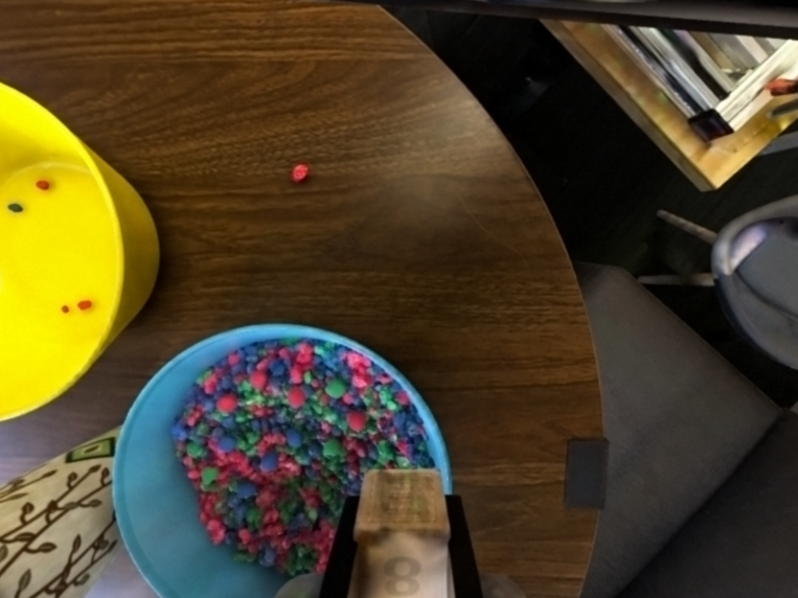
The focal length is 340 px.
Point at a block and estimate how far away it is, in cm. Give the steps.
Pixel: (416, 587)
Endpoints: (357, 546), (447, 545)
Apparent size = sqrt((447 - 357)^2 + (546 - 545)^2) = 90 px
Real size: about 2.6 cm
Depth = focal length * real size / apparent size = 340 * 2.6 / 90 = 9.8 cm
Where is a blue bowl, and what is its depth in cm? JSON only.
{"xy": [223, 587], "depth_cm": 19.1}
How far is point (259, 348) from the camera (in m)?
0.192
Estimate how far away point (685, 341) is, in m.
0.885
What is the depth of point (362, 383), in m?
0.182
